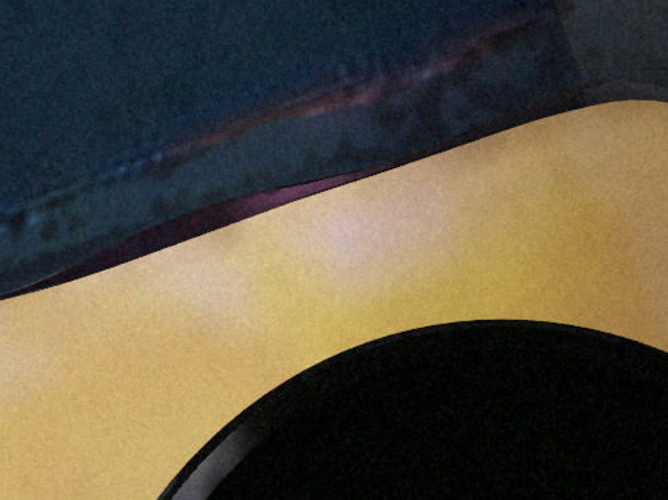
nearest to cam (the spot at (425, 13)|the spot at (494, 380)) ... The spot at (494, 380).
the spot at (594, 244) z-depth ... 8 inches.
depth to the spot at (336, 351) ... 9 inches.
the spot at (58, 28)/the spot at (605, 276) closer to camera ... The spot at (605, 276).
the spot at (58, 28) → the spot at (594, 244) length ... 7 inches.
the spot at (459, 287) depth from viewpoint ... 8 inches.
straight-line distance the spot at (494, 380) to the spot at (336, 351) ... 6 inches.
